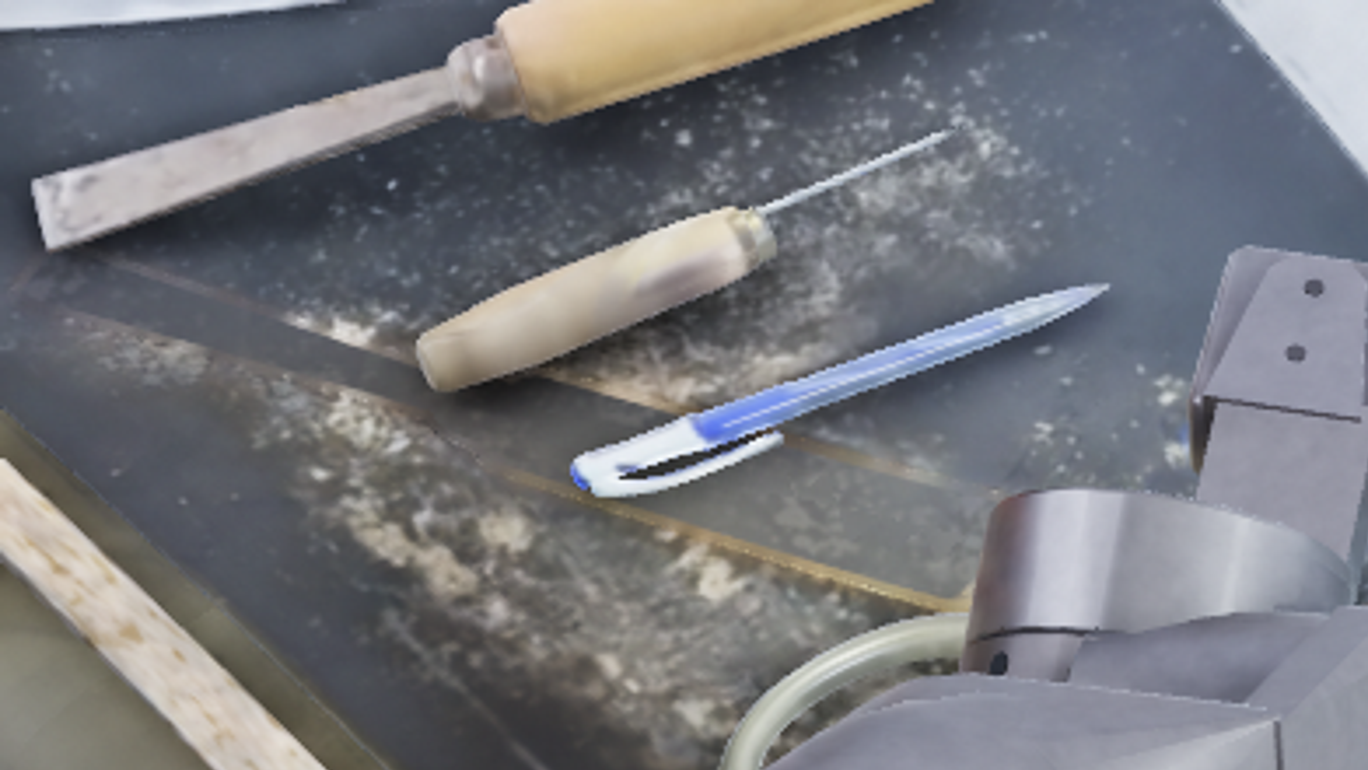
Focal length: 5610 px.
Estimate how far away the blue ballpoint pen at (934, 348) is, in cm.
143.5
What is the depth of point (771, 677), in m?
1.364
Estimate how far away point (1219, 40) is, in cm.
145.1
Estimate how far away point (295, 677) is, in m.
1.348
